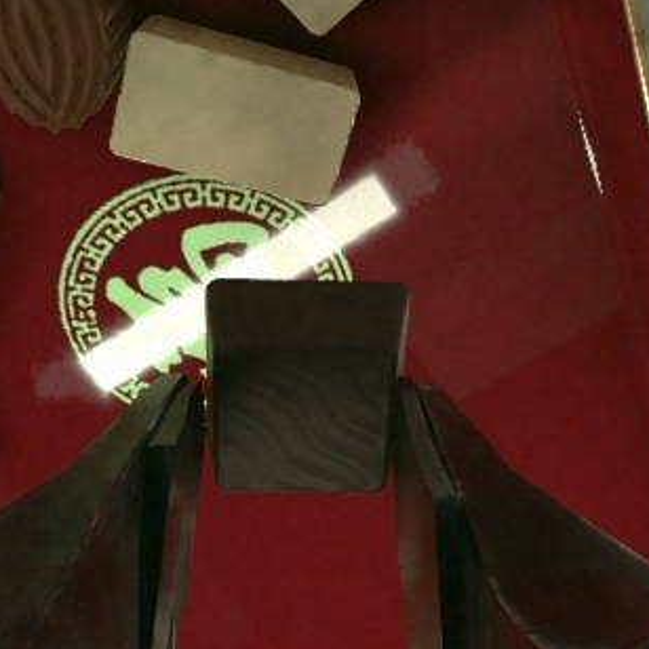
Between the spot at pixel [616, 384] and the dark chocolate near [306, 352], the nearer to the camera turns out to be the dark chocolate near [306, 352].
Between the spot at pixel [397, 612] and the spot at pixel [161, 205], the one lying at greater depth is the spot at pixel [397, 612].
Between the spot at pixel [291, 321] and the spot at pixel [201, 100], the one more in the foreground is the spot at pixel [291, 321].
From the viewpoint of this photo, the spot at pixel [479, 93] is 18.4 cm away.
The z-distance from the camera to the spot at pixel [350, 51] is 18.0 cm.
